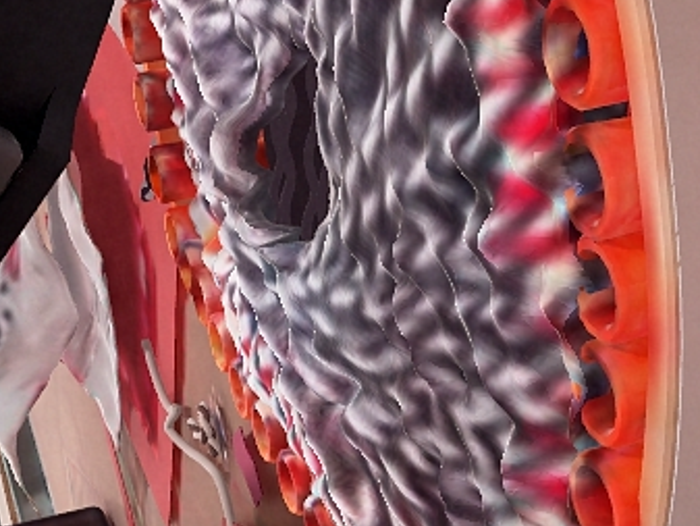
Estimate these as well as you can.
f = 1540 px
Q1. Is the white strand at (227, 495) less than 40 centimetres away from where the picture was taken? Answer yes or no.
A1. Yes

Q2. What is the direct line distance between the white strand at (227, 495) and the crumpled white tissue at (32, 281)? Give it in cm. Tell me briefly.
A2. Around 8.9 centimetres, point to point.

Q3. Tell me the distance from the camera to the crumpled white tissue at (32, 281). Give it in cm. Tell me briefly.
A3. 37.0 centimetres from the camera.

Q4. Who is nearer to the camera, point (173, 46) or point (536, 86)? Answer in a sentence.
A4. The closer one is point (536, 86).

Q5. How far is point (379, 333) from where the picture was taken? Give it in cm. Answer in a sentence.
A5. It's roughly 14.6 centimetres from the lens.

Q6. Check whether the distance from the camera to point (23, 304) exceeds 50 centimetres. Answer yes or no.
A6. No

